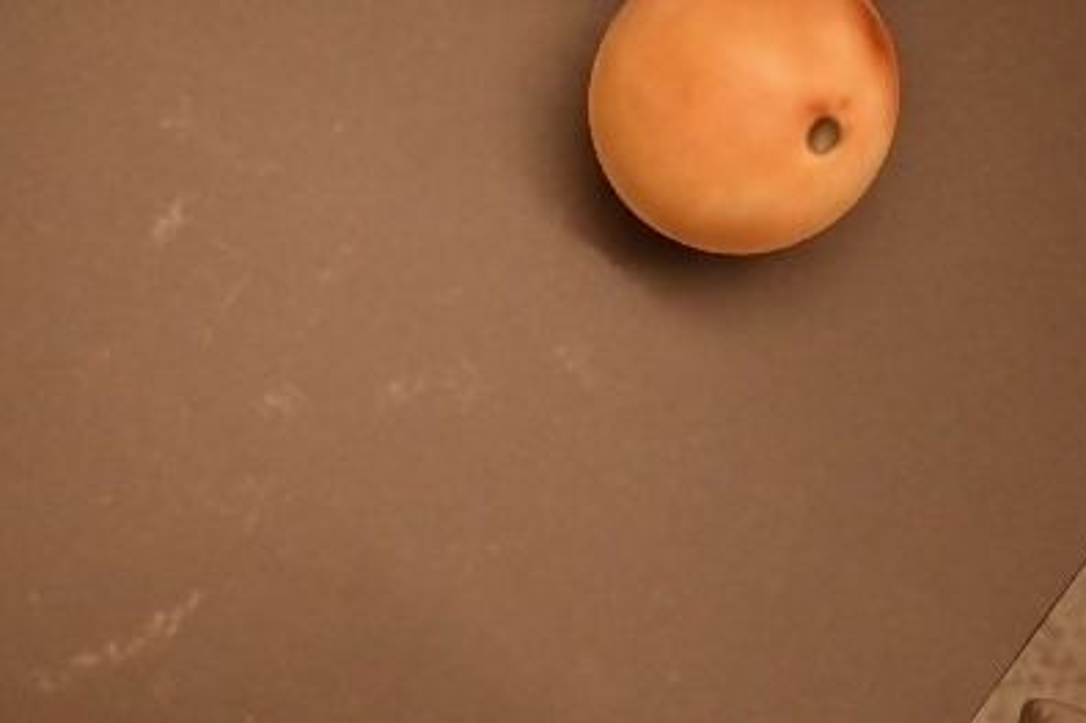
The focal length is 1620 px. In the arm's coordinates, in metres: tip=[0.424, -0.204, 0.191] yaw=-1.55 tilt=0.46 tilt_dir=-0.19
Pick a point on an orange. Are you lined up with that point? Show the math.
Orange: at (798, 111)
Where the gripper would land: (368, 618)
Error right in the picture ≈ 0.068 m
Error up in the picture ≈ 0.089 m
Picture right, in the arm's axes = (cos(yaw), sin(yaw)) = (cos(-1.55), sin(-1.55)) = (0.021, -1.000)
Picture up, in the arm's axes = (-sin(yaw), cos(yaw)) = (1.000, 0.021)
Move = error right × picture right + error up × picture up = 0.068 × (0.021, -1.000) + 0.089 × (1.000, 0.021) = (0.090, -0.066) m
New position = tip + move = (0.424, -0.204) + (0.090, -0.066) = (0.514, -0.270) m
Length of the move = √(0.090² + (-0.066)²) = 0.112 m
Lined up (within 0.02 m)? 0.112 ≥ 0.02, so no
